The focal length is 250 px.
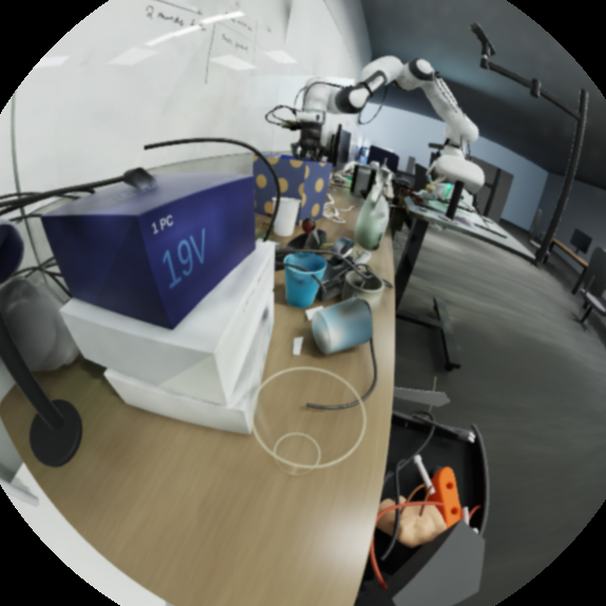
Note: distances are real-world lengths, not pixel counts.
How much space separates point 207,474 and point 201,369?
143 mm

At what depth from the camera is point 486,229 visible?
0.805 m

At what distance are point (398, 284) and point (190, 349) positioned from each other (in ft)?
3.884

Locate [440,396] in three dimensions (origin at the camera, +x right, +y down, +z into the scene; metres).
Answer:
(0.319, 0.221, 0.490)

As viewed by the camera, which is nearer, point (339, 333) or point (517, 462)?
point (339, 333)

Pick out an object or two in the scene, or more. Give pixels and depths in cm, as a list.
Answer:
- dark blue carton (182,228): 17.6 cm
- grey blue cup (336,323): 35.3 cm
- flat white box (258,348): 30.0 cm
- bottle (375,206): 68.5 cm
- white carton (193,345): 18.6 cm

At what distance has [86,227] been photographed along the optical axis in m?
0.137

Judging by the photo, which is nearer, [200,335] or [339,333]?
[200,335]

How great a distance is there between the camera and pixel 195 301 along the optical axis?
0.220 meters

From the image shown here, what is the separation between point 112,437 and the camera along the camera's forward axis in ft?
0.725

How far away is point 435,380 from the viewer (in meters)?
1.091

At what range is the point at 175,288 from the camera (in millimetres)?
186

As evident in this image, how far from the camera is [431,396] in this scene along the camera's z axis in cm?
49.7

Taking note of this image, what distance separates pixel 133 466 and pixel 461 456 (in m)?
0.659

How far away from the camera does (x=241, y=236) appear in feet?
0.929

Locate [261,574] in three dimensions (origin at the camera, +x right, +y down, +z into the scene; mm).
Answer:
(-43, 271, 136)

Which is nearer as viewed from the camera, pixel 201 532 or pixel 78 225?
pixel 78 225

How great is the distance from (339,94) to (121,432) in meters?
0.965
